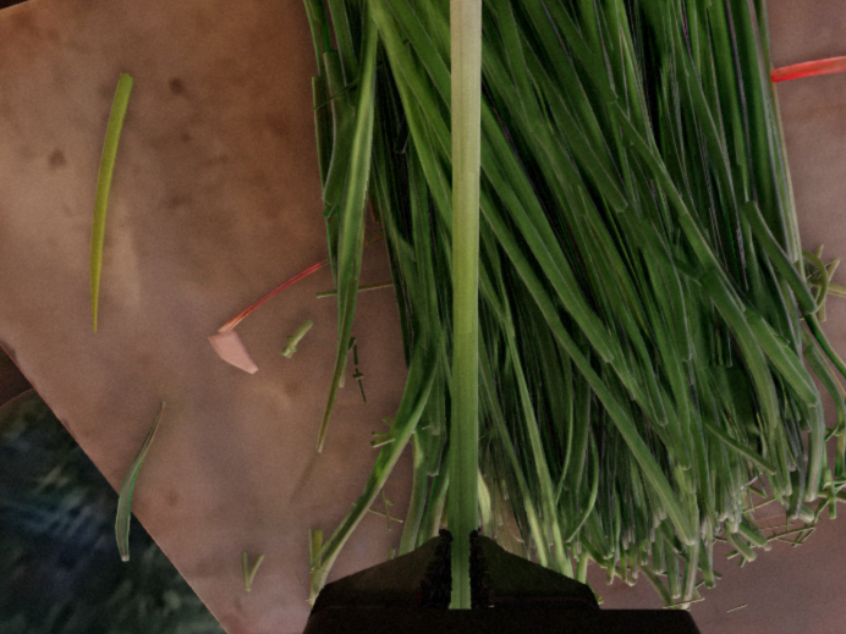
<question>Which direction, left or right, aligns the end effector with the green leaf at <124, 521>?</question>
<answer>Left</answer>
<question>Compared with the jaws, is the stray green leaf at <97, 213> on the left or the right?</question>
<answer>Left</answer>
<question>In the wrist-mounted camera's frame, is an up or a down shift needed to point at the stray green leaf at <97, 213>?</question>
<answer>Up</answer>
<question>In gripper-forward terms, how far away is the green leaf at <124, 521> from the tips in meters?</question>
<answer>0.158 m</answer>
<question>Would the gripper still be short of the stray green leaf at <97, 213> after advancing 0.039 m in the direction it points?</question>
<answer>Yes</answer>
